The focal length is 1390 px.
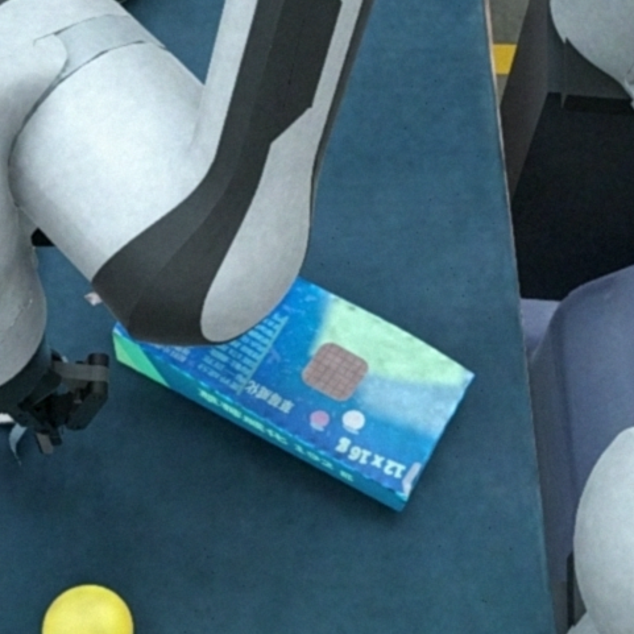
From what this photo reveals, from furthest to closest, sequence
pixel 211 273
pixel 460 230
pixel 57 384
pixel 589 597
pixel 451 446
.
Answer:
pixel 460 230, pixel 451 446, pixel 57 384, pixel 211 273, pixel 589 597

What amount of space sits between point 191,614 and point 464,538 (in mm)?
173

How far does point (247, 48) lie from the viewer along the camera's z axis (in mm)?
509

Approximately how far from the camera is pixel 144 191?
0.559 meters

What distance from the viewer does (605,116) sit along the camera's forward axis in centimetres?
102.8

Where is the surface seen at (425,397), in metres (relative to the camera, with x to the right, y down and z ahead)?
(0.066, 0.049, 0.849)

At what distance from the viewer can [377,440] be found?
835mm

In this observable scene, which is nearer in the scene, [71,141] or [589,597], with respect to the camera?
[589,597]

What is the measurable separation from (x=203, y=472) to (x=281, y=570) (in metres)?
0.079

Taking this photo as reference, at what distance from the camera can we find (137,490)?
86.1cm

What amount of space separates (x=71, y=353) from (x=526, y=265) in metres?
0.493

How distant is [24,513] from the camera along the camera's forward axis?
0.852m

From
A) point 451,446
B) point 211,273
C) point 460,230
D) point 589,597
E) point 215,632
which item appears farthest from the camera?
point 460,230

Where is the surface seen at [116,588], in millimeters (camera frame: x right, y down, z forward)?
(-120, 163, 835)

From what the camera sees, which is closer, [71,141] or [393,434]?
[71,141]

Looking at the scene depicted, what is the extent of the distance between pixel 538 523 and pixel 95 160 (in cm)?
41.8

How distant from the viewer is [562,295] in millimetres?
1293

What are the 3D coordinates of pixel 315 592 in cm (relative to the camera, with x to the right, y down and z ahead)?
(-0.1, 16.7, 83.8)

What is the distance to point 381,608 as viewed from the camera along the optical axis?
0.836 metres

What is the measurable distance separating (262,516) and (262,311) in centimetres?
28.8

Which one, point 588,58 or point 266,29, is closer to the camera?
point 266,29

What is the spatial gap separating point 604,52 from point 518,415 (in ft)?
0.897

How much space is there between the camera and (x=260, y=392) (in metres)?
0.846
